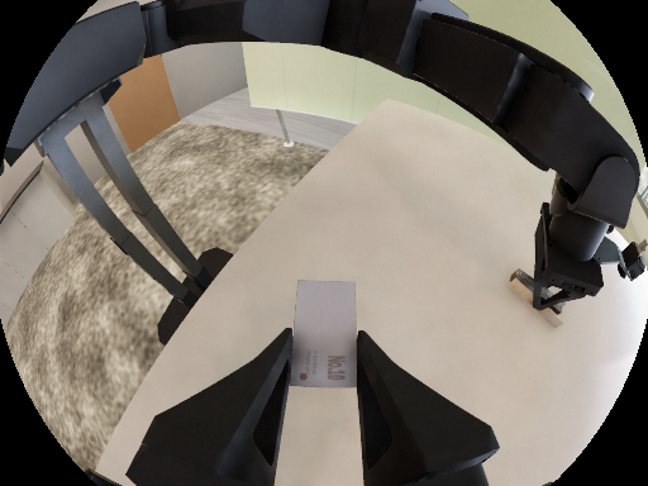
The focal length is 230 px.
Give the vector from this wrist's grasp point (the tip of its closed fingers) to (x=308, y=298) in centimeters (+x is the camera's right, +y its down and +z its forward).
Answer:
(-0.8, -1.9, 0.6)

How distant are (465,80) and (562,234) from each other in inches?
5.89

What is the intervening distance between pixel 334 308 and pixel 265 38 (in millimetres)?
348

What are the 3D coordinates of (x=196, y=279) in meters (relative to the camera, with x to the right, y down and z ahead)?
(-0.430, 0.122, 0.686)

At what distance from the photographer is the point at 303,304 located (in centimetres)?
10.7

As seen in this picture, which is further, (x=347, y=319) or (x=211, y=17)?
(x=211, y=17)

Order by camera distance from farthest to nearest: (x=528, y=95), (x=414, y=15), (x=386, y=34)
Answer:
(x=386, y=34)
(x=414, y=15)
(x=528, y=95)

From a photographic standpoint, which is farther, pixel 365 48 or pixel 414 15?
pixel 365 48

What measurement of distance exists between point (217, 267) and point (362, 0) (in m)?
1.20

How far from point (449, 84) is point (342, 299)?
0.19m

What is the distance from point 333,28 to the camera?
0.690 ft

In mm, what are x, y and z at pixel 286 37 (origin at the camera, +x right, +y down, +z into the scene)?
(-53, -292, 229)

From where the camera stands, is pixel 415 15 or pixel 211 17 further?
pixel 211 17

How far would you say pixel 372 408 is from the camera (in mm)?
75

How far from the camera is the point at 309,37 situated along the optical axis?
23.8 cm

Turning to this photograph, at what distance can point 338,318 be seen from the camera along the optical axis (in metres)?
0.10

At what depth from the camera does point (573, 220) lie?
0.330 feet

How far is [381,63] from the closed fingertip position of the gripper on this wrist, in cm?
26.1

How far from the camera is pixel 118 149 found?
11.86 inches

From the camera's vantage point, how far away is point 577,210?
0.286 ft

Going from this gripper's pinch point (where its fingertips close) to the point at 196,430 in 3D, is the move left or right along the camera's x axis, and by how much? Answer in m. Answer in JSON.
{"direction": "left", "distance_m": 0.026}

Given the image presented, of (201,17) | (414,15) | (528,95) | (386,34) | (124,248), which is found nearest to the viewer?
(528,95)

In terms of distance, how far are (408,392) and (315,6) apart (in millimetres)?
400

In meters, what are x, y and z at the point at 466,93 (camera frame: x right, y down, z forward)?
(0.111, -0.117, 0.127)

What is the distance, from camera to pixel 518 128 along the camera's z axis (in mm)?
102

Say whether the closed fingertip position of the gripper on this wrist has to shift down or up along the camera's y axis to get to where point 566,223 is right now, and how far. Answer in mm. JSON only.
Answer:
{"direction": "up", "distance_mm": 62}

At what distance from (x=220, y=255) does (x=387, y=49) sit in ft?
3.91
